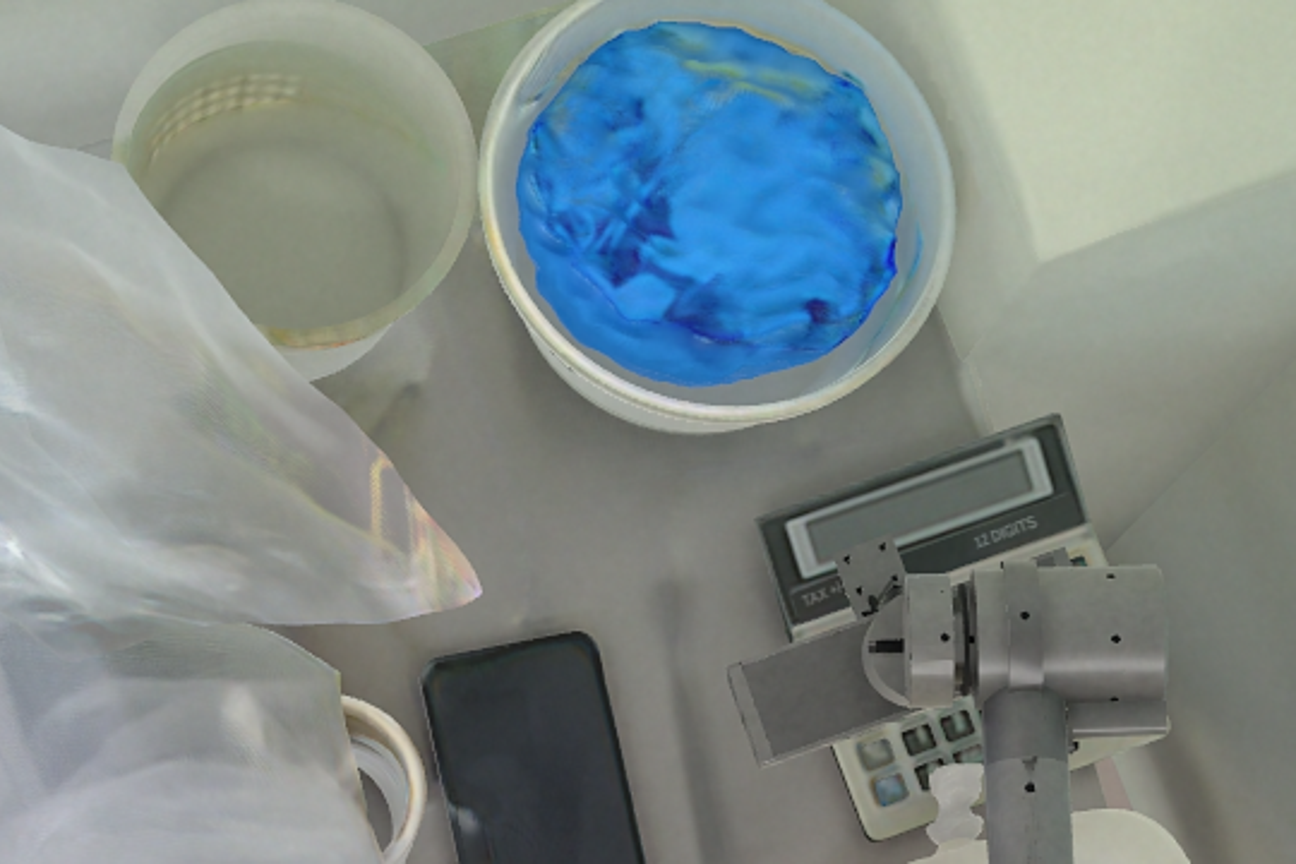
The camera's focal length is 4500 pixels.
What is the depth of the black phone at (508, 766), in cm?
201.6
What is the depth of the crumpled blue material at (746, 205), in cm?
200.9
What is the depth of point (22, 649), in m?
1.878
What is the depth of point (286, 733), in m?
1.874
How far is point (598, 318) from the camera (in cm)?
195.7
